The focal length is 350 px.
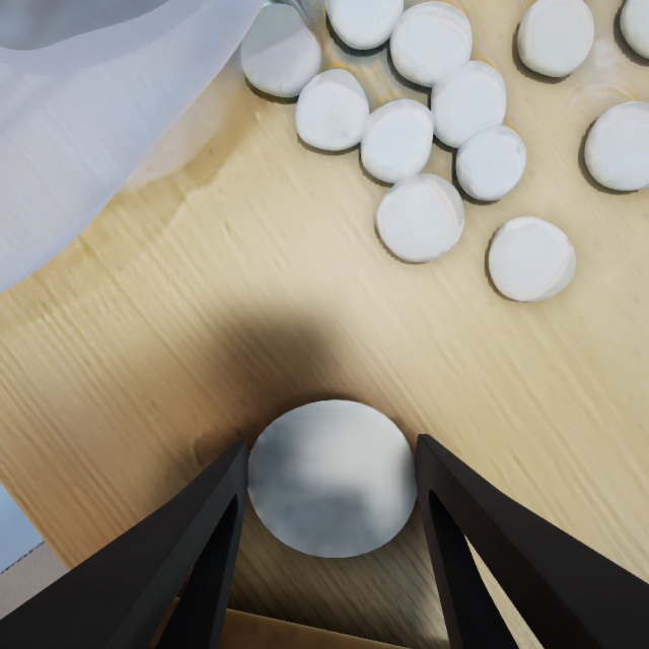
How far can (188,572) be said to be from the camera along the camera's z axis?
0.206 ft

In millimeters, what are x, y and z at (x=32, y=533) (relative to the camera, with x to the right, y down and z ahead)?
(-764, 549, 915)

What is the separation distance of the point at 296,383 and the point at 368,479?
4.1 cm

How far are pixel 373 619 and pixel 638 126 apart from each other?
0.646 ft

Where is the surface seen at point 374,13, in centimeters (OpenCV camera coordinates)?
(1.6, -10.2, 11.4)

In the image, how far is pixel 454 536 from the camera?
8.6 cm

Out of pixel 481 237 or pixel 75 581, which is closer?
pixel 75 581

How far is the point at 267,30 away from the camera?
0.114 metres

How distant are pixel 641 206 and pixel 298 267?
122 mm

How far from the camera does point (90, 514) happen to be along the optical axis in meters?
0.134

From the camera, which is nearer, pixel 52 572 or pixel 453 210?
pixel 453 210

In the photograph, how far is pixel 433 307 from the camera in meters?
0.126

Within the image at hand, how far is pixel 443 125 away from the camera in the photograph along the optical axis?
0.116m

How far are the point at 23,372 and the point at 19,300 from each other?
27 mm

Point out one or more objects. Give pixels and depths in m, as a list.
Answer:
- small white dough disc [319,448]: 0.105 m

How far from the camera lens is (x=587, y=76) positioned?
120 mm

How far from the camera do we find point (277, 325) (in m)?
0.128

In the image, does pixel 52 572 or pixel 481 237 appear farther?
pixel 52 572
